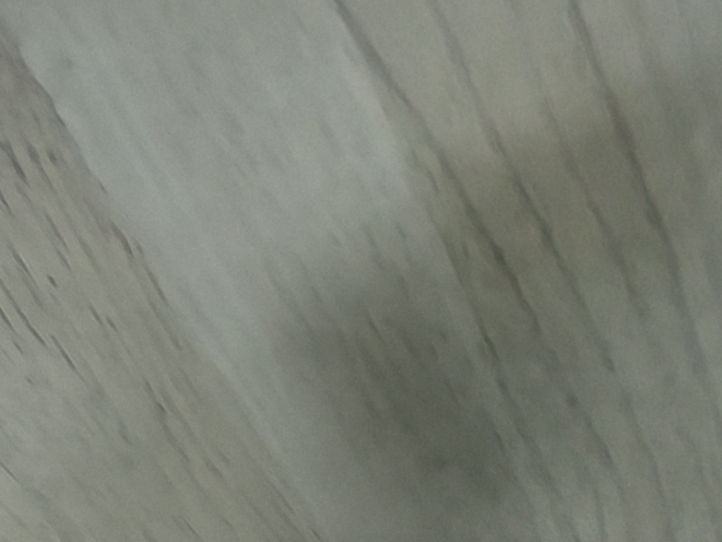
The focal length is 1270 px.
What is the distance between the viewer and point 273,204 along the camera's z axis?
222 millimetres

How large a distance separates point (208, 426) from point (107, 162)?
60 millimetres

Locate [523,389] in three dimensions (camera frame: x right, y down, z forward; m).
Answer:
(0.031, 0.023, 0.242)

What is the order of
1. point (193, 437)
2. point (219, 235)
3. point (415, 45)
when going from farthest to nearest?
point (193, 437) > point (219, 235) > point (415, 45)

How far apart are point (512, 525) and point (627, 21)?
112 millimetres

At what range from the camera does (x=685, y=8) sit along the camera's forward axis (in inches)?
7.81

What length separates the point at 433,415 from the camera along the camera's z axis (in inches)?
9.72

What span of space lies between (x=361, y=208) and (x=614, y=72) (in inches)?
1.93

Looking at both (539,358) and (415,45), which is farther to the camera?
(539,358)

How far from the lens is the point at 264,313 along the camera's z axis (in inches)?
9.25

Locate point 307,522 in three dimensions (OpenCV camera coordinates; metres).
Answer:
(-0.011, 0.053, 0.264)

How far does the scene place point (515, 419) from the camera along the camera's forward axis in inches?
9.70

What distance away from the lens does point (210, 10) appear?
7.98 inches

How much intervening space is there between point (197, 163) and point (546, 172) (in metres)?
0.06

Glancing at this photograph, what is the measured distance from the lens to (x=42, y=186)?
0.728 ft

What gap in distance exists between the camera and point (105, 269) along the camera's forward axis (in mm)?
231

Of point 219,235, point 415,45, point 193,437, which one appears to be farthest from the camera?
point 193,437

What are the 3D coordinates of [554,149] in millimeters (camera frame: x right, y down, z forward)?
(33, -21, 213)

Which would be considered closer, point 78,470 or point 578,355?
point 578,355

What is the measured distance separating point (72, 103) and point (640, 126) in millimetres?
94

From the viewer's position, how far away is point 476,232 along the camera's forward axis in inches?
8.78

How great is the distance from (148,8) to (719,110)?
94 millimetres

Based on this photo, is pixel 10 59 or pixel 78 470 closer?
pixel 10 59
